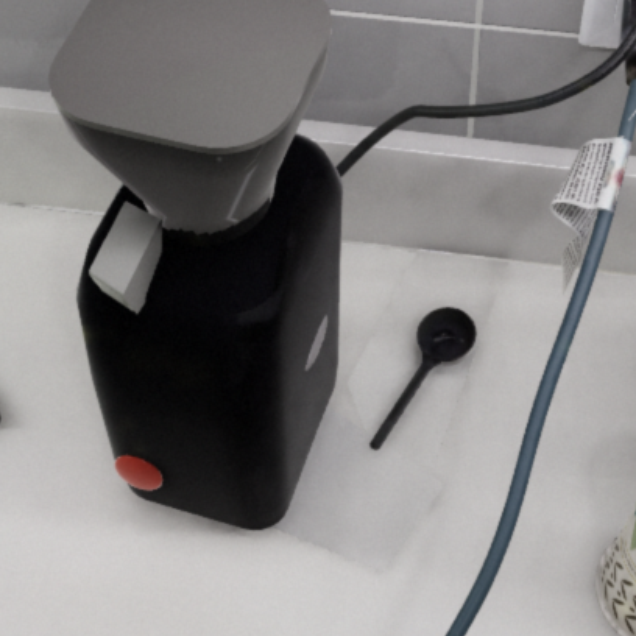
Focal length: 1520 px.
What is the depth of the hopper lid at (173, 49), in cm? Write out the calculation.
Real size ≈ 12.2 cm
Opposite edges: (73, 26), (309, 81)
Size in the image = √((309 - 73)² + (81 - 26)²) = 242 px
Depth = focal length × real size / size in the image = 1520 × 12.2 / 242 = 76.6 cm
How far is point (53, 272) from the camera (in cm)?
108.1
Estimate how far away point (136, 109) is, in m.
0.700
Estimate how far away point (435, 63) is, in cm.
95.8
